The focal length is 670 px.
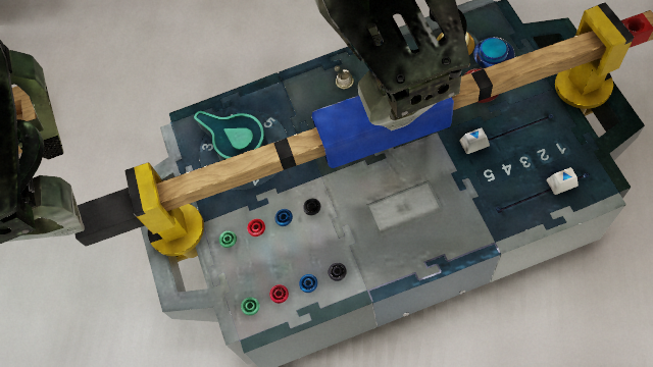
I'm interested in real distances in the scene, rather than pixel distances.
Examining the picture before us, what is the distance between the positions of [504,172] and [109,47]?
1.485 feet

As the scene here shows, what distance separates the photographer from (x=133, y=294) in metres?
0.60

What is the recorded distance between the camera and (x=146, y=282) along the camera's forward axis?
0.60 meters

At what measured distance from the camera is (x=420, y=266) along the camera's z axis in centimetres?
49.0

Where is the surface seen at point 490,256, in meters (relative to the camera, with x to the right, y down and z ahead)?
(0.120, 0.053, 0.488)

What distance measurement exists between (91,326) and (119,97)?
9.51 inches

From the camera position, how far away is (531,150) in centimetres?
52.0

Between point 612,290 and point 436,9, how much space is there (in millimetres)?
334

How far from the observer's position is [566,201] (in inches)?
19.63

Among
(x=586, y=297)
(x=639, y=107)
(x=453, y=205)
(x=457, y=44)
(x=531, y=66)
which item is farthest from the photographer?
(x=639, y=107)

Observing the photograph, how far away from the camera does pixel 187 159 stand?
0.55 m

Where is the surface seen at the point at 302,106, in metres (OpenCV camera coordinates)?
(-0.020, -0.065, 0.561)

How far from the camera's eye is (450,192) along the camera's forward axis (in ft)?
1.68

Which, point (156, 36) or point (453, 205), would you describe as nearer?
point (453, 205)

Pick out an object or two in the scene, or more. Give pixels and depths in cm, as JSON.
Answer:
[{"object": "yellow support", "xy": [587, 85], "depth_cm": 51.6}, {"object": "bar", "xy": [296, 145], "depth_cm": 46.9}]

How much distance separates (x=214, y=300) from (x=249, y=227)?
0.06 m

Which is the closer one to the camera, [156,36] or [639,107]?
[639,107]

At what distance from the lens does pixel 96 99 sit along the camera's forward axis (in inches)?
27.52
